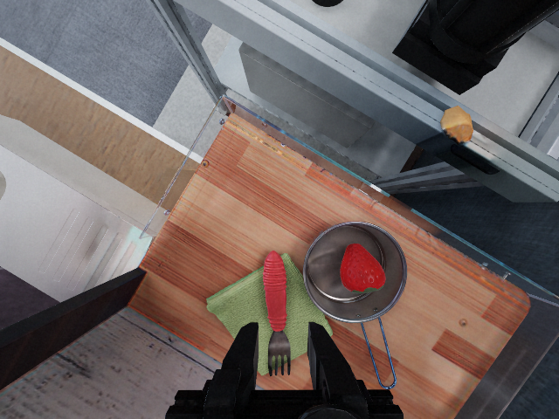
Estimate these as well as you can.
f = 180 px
Of the silver metal pan located at column 348, row 308 and the red strawberry located at column 356, row 274, the shallower in depth is the red strawberry.
Pixel column 270, row 193 sits eight inches from the camera.
In the depth comparison of pixel column 171, row 142 and the fork located at column 273, row 295, the closer one is the fork located at column 273, row 295.
The depth of pixel column 148, row 122 exceeds that of pixel column 186, row 47 by fourteen inches.
The actual distance between pixel column 438, row 388 and the silver metal pan located at column 348, row 308 is close to six inches.
A string stretched from the fork located at column 273, row 295 to the red strawberry located at column 356, row 274 would measure three inches.
Of pixel column 438, row 388 and pixel column 214, row 390, the camera is farther from pixel column 438, row 388.
